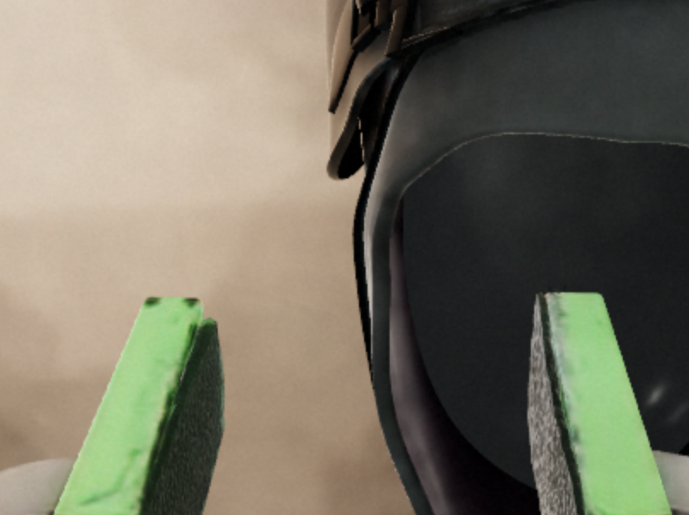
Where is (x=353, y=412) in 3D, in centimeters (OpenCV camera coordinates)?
(0.3, 4.4, 26.3)

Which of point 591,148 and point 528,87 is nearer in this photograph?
point 528,87

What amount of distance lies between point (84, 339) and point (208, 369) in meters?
0.165

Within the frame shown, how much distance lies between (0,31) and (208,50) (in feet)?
0.163

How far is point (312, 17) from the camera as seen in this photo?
20.1 centimetres

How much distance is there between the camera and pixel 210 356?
0.112 metres

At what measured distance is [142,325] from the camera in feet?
0.368

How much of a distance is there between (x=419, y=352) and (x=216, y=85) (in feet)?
0.257

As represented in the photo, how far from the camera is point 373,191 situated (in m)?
0.128

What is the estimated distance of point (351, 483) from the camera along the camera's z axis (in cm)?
28.0

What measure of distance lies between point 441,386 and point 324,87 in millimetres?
73

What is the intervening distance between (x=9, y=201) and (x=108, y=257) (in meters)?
0.029

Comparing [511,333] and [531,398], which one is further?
[511,333]

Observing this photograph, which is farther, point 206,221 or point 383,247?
point 206,221

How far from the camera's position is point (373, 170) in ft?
0.434

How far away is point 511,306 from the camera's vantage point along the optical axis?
18.9cm

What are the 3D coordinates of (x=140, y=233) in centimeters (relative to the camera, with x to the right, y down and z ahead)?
(-5.3, -0.6, 24.3)

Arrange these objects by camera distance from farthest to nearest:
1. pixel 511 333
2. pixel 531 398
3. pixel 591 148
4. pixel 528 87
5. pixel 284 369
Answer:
1. pixel 284 369
2. pixel 511 333
3. pixel 591 148
4. pixel 531 398
5. pixel 528 87

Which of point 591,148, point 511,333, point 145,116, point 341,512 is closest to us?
point 591,148

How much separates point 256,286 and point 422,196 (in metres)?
0.084

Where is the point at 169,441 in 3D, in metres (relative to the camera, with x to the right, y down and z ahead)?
(-0.018, 0.019, 0.096)

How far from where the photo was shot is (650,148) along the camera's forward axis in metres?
0.167

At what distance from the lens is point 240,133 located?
221mm
